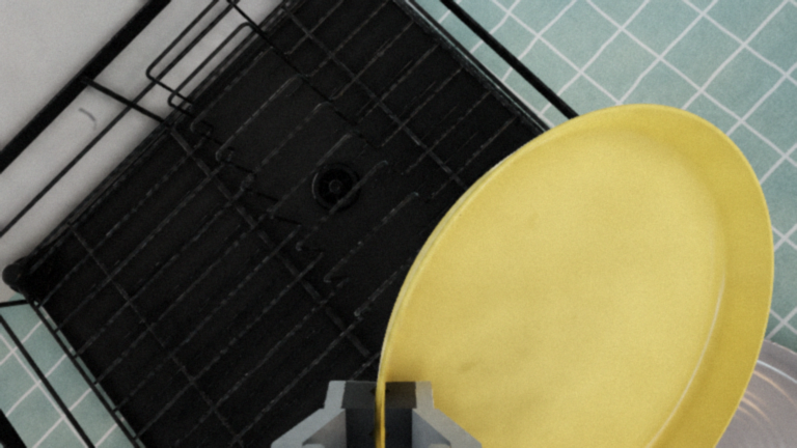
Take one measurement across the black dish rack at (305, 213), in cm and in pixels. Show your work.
True size: about 44.1 cm
Edge pixels: (83, 377), (435, 19)
Size in the image = sqrt((435 - 83)^2 + (377 - 19)^2) = 502 px
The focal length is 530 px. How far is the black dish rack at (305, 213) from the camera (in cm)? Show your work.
Depth = focal length * true size / size in the image = 530 * 44.1 / 502 = 46.6 cm
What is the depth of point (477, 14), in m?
0.466
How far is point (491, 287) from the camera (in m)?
0.191
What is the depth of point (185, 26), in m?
0.417
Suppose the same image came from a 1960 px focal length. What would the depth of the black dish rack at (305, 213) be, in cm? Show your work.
Depth = focal length * true size / size in the image = 1960 * 44.1 / 502 = 172.2 cm
